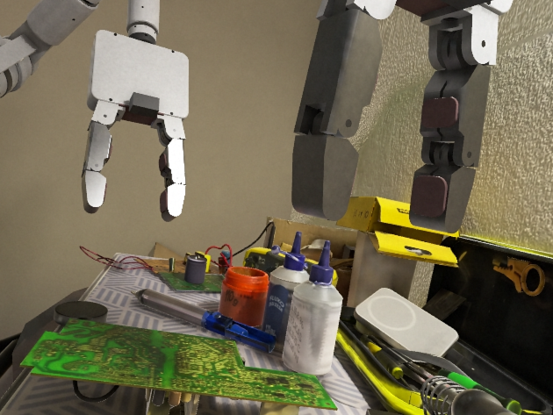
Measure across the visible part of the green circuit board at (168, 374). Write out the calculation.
Actual size: about 22.1 cm
Edge pixels: (27, 355), (329, 397)
Size in pixels = sqrt((329 - 27)^2 + (397 - 355)^2) = 305 px
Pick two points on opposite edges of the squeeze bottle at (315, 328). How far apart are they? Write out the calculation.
Actual size: about 5.0 cm
Edge pixels: (288, 323), (336, 332)
Size in pixels = sqrt((336 - 288)^2 + (332 - 323)^2) = 49 px
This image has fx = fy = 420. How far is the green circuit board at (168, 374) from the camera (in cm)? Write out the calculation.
Depth = focal length * actual size / size in pixels = 420 * 22.1 / 305 = 30.4 cm
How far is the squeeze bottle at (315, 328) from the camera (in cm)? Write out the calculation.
Depth = focal length * actual size / size in pixels = 420 * 5.0 / 49 = 42.9 cm
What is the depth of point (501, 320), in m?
0.497
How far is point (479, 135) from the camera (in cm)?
32.3
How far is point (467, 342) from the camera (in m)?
0.540
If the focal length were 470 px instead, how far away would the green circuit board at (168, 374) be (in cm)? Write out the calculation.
Depth = focal length * actual size / size in pixels = 470 * 22.1 / 305 = 34.1 cm
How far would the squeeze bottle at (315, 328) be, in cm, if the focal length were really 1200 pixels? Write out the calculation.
Depth = focal length * actual size / size in pixels = 1200 * 5.0 / 49 = 122.4 cm
